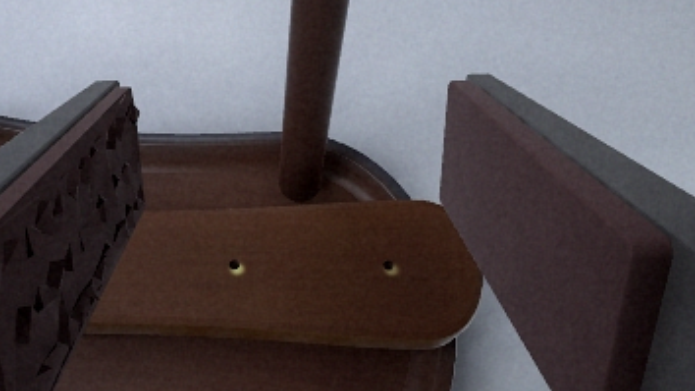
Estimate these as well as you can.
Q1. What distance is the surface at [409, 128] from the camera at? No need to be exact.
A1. 26 centimetres

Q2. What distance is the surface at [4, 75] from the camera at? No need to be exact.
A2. 24 centimetres

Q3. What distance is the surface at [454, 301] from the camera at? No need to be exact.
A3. 19 centimetres

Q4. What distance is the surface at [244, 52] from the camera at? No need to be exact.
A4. 26 centimetres

